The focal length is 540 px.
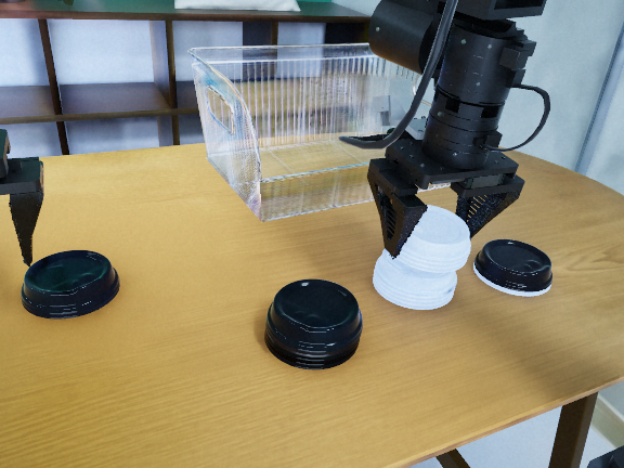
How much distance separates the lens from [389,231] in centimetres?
49.3

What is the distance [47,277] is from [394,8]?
1.250 feet

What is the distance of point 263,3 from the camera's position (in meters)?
1.726

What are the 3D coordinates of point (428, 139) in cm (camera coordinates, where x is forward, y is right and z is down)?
(44.7, 9.8, -8.0)

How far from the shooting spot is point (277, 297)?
1.476 ft

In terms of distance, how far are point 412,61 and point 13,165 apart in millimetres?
313

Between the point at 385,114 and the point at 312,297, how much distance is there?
195mm

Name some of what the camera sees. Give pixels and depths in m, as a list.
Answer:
- black lid (514,274): 0.534 m

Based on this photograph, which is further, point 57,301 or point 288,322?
point 57,301

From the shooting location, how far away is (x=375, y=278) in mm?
534

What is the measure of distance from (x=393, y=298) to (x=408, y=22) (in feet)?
0.809

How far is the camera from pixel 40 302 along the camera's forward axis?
18.24 inches

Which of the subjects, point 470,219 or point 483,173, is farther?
point 470,219

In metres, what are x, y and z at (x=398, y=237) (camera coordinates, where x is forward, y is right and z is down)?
(0.472, 0.077, 0.003)

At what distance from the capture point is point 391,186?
44.4 centimetres

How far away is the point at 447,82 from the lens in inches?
16.32

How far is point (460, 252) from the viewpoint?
488mm

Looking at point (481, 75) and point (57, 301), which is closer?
point (481, 75)
